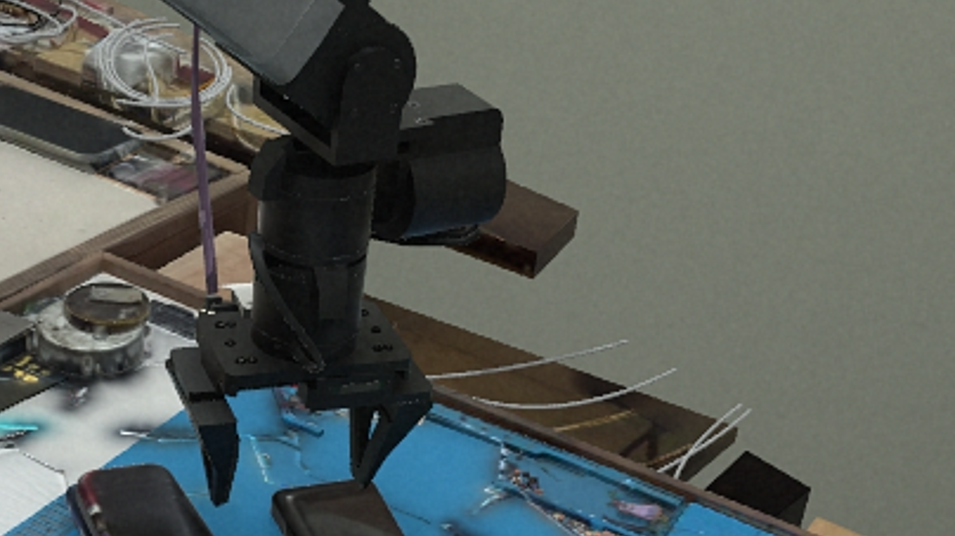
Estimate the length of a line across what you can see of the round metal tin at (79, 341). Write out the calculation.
Actual size: about 7.1 cm
Endpoints: (35, 327), (138, 361)
Size in pixels = sqrt((138 - 35)^2 + (361 - 327)^2) = 108 px
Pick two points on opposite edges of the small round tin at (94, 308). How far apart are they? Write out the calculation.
Actual size: about 5.6 cm
Endpoints: (64, 308), (148, 308)
Size in pixels = 148 - 64 = 84 px
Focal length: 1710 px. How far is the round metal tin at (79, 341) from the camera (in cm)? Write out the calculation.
Depth = focal length * actual size / size in pixels = 1710 * 7.1 / 108 = 112.4 cm
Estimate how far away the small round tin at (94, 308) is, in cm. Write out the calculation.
Depth = focal length * actual size / size in pixels = 1710 * 5.6 / 84 = 114.0 cm
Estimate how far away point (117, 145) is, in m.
1.42
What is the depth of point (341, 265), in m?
0.85
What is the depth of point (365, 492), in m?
1.03
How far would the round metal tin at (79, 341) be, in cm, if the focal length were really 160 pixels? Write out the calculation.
Depth = focal length * actual size / size in pixels = 160 * 7.1 / 108 = 10.5 cm
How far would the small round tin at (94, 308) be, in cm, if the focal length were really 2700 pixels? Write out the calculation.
Depth = focal length * actual size / size in pixels = 2700 * 5.6 / 84 = 180.0 cm
